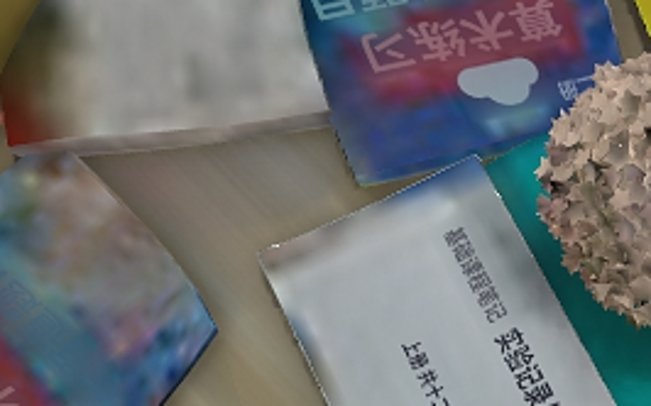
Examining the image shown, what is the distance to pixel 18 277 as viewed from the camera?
1137 millimetres

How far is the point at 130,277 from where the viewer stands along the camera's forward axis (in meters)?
1.125

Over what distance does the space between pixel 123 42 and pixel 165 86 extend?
0.039 meters

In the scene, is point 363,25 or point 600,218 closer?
point 600,218

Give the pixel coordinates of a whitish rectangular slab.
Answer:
(104,30)

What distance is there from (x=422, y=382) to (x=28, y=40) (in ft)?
1.066

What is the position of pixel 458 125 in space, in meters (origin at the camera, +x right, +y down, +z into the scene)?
(0.075, -0.043, 1.079)

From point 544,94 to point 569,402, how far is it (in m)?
0.172

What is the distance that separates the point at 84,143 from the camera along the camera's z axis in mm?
1143

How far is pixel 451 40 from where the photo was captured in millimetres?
1089

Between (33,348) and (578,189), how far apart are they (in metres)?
0.381

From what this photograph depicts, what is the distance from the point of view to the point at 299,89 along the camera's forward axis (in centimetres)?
111.3

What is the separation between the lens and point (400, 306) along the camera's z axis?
1.066m

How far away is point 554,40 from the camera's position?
1.076 metres

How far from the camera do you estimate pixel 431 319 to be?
1.059 m

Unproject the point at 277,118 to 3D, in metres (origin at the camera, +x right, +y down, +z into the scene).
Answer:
(-0.028, -0.049, 1.112)
